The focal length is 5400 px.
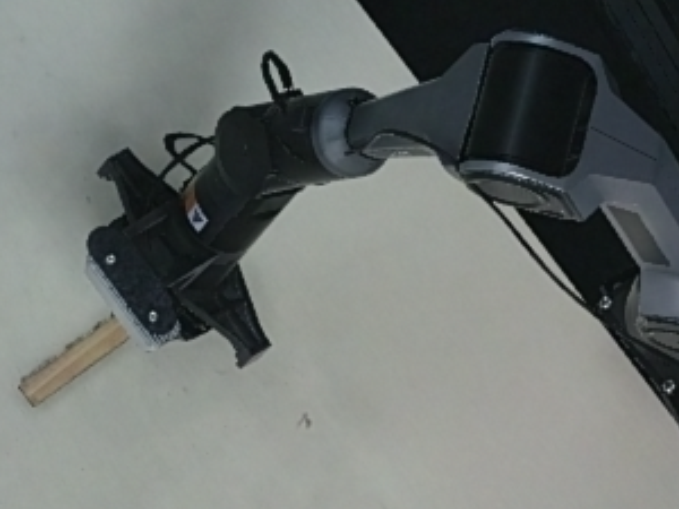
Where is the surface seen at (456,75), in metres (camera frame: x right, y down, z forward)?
(0.070, -0.108, 3.265)

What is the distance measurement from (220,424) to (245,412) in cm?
1.8

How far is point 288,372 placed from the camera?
362.4 cm

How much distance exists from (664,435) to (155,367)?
345 millimetres

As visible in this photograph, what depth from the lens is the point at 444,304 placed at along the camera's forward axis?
3.642m

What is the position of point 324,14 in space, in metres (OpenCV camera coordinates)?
(-0.010, -0.164, 3.687)

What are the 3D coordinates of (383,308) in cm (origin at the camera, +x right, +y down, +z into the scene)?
(3.0, 3.7, 363.9)

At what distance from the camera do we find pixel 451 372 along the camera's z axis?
363.1 cm

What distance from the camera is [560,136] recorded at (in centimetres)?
322.5

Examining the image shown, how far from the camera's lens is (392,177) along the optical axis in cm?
366.1

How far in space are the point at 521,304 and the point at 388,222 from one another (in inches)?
4.17

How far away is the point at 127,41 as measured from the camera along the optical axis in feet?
12.051

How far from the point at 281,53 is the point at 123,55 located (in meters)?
0.108

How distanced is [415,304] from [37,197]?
0.265 meters

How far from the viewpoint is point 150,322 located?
3.473m

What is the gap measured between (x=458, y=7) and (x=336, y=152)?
944 mm

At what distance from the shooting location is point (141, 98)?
366.4cm

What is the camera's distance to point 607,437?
3.627m
